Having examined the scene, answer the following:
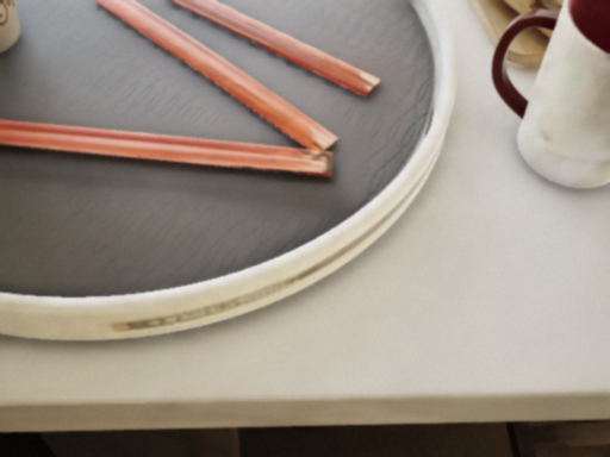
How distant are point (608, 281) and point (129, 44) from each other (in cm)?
34.7

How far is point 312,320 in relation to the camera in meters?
0.358

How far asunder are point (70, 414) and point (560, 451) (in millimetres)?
1138

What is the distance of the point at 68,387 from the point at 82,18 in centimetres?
27.5

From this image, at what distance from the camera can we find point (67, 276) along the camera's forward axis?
33.9 centimetres

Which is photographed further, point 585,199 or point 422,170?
point 585,199

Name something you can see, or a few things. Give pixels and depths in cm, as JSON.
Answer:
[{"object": "reddish-brown stick", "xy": [213, 13], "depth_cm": 47.7}]

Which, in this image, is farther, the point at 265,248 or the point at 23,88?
the point at 23,88

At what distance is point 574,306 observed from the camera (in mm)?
372

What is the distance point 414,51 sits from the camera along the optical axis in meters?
0.469

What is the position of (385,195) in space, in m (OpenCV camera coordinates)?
(0.045, -0.018, 0.367)

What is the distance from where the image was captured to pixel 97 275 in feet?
1.116

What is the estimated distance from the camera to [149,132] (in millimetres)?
405

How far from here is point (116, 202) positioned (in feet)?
1.215

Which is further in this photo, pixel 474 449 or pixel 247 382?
pixel 474 449

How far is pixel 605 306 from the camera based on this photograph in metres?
0.374

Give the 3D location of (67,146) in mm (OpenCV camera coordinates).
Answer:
(-141, -48, 390)

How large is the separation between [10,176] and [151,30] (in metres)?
0.151
